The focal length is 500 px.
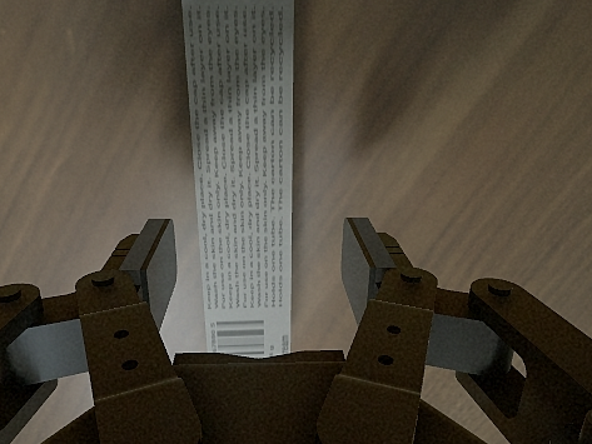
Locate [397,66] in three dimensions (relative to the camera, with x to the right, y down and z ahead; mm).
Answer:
(35, -54, 178)

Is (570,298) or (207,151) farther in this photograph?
(570,298)

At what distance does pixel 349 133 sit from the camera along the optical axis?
0.186 meters

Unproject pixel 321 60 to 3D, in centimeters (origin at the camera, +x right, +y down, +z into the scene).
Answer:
(0.8, -5.6, 17.5)

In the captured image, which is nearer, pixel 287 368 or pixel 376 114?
pixel 287 368

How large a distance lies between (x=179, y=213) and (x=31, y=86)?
0.066m

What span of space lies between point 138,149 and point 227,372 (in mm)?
118

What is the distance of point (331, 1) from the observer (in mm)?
168

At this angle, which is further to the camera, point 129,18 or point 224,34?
point 129,18

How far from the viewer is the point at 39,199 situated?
18.6 centimetres

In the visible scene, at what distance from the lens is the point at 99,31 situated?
16.5 cm

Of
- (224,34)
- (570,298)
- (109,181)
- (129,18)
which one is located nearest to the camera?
(224,34)

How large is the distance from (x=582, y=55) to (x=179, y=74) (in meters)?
0.142

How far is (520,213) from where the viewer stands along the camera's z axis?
20.5 cm

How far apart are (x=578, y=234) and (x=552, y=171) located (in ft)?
0.106

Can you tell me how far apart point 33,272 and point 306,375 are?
0.154 meters

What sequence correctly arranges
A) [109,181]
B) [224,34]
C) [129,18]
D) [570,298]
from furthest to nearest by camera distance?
1. [570,298]
2. [109,181]
3. [129,18]
4. [224,34]

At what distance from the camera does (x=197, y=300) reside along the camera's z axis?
20.8cm

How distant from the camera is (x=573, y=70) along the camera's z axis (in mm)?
184

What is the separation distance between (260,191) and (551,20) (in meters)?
0.116

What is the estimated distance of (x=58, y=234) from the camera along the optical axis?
0.192 m

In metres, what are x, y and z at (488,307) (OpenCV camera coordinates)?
(0.040, 0.018, 0.106)

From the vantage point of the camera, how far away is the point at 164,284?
141mm
